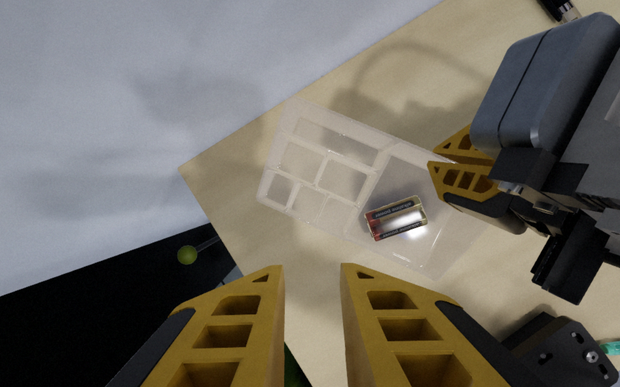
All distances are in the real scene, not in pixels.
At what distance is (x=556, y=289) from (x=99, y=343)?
1.743 ft

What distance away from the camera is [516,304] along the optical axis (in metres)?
0.268

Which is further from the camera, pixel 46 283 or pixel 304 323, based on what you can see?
pixel 46 283

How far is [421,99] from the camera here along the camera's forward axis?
0.263 metres

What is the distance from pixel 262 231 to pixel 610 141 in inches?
9.33

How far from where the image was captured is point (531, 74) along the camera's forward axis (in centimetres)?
8.3

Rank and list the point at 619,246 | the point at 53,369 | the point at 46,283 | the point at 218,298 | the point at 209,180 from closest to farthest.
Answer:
the point at 218,298 < the point at 619,246 < the point at 209,180 < the point at 53,369 < the point at 46,283

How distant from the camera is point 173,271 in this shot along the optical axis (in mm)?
629

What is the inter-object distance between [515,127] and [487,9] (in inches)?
10.48

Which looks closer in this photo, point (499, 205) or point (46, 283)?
point (499, 205)

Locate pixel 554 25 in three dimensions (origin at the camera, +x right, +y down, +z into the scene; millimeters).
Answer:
(239, -165, 263)

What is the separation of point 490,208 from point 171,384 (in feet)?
0.504

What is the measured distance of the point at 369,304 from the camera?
0.065m

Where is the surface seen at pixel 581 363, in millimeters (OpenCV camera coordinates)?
(243, 153, 243)

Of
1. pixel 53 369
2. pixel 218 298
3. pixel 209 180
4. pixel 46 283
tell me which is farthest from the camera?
pixel 46 283

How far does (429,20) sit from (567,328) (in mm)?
314

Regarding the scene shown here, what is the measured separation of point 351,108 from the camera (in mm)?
262

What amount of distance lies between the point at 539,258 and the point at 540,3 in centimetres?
26.7

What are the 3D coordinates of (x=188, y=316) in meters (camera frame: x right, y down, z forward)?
(-0.029, 0.029, 0.061)

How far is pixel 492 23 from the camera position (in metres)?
0.262

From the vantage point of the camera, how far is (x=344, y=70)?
0.261 m

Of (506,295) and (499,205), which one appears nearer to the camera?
(499,205)

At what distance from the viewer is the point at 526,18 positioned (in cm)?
26.3
